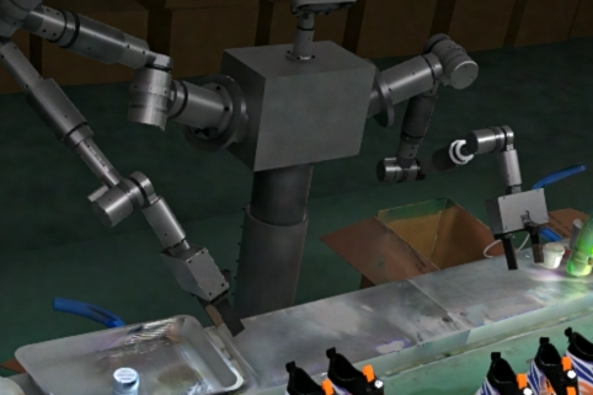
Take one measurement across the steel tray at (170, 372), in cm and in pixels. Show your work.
Real span ≈ 37.1 cm
Edges: (41, 391), (225, 354)
Apparent span = √((225 − 41)² + (391 − 354)²) = 188 px
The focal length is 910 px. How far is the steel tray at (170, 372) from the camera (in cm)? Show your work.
Distance = focal length × real span ÷ apparent span = 910 × 37.1 ÷ 188 = 179.6 cm
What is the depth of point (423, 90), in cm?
216.7
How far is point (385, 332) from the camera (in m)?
2.04
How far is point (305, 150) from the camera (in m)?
2.05
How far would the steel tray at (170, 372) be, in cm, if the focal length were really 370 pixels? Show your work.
Distance = focal length × real span ÷ apparent span = 370 × 37.1 ÷ 188 = 73.0 cm
